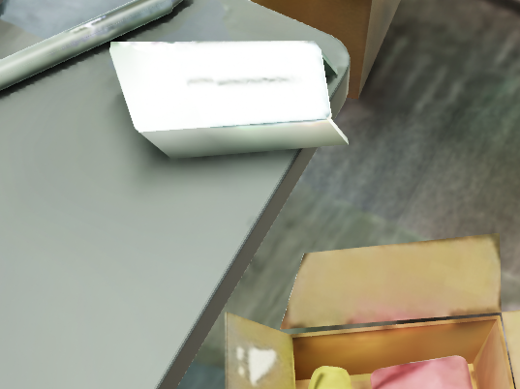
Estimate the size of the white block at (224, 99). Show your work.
Actual span ~ 8.0 cm
Edge pixels: (126, 100), (329, 99)
Span in pixels = sqrt((329 - 126)**2 + (100 - 99)**2) = 203 px
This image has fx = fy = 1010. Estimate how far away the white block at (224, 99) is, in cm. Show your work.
Distance = focal length * actual span / span in pixels = 1010 * 8.0 / 203 = 39.8 cm
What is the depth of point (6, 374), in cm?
37.0
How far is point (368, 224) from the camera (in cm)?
123.9
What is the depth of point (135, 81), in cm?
40.1
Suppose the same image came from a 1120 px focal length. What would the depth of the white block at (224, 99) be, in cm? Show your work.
Distance = focal length * actual span / span in pixels = 1120 * 8.0 / 203 = 44.1 cm
